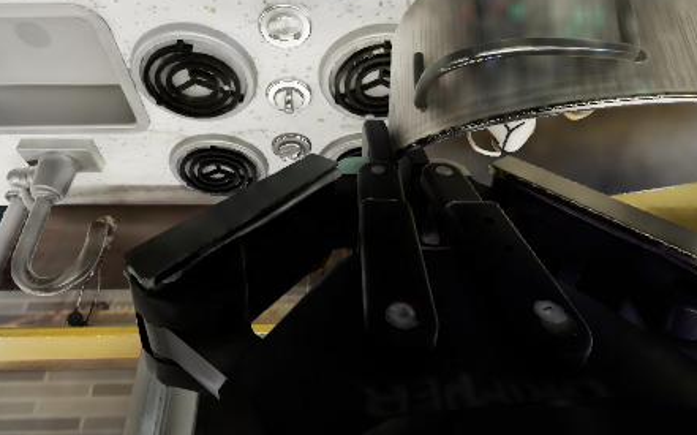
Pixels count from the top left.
depth from camera for the sink located at (8, 54)
Answer: 50.7 cm
what depth is the surface at (263, 328) at
Answer: 45.8 cm
Of the surface at (433, 244) and the faucet located at (27, 283), which one is farther from the camera?
Answer: the faucet located at (27, 283)
Tell me the distance from the viewpoint to the surface at (119, 201).
Answer: 68.2 cm
Can you estimate how far the surface at (290, 100) is from the sink located at (8, 54)?
Answer: 35.8 cm
how far is the faucet located at (27, 283) from the surface at (351, 215) in real life
Answer: 49.3 cm
